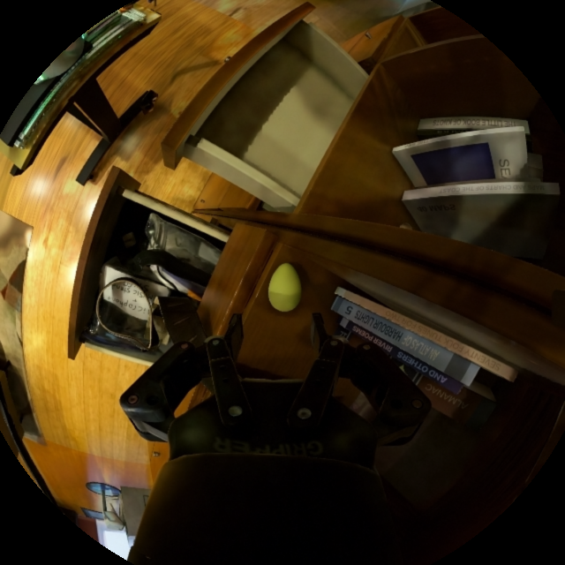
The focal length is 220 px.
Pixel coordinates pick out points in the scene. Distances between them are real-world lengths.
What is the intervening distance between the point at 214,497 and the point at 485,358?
223 millimetres

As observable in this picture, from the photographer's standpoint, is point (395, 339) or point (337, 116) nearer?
point (395, 339)

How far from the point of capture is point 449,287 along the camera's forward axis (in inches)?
3.69

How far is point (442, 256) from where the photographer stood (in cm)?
10.1

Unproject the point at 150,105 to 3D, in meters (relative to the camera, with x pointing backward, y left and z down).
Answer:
(-0.725, 0.683, -0.916)

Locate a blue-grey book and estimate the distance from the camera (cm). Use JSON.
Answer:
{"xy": [395, 333], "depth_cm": 22.3}

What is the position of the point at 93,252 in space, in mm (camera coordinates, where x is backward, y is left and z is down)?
(-263, 309, -48)

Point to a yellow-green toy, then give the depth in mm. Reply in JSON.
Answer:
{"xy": [280, 292], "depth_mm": 227}

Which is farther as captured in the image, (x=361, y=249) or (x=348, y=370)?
(x=361, y=249)

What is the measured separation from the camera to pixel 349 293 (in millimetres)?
286

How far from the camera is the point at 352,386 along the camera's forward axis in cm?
43.8

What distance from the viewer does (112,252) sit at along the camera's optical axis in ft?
1.161

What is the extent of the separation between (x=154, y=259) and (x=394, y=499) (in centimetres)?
65.2

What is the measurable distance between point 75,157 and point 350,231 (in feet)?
4.751

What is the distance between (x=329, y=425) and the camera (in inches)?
2.77

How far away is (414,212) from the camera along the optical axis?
33.3 cm

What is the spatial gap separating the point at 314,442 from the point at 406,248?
0.119 m

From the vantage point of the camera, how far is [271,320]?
271 millimetres

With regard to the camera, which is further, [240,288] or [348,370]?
[240,288]

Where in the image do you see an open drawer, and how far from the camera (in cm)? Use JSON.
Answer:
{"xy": [98, 244], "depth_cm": 27.7}
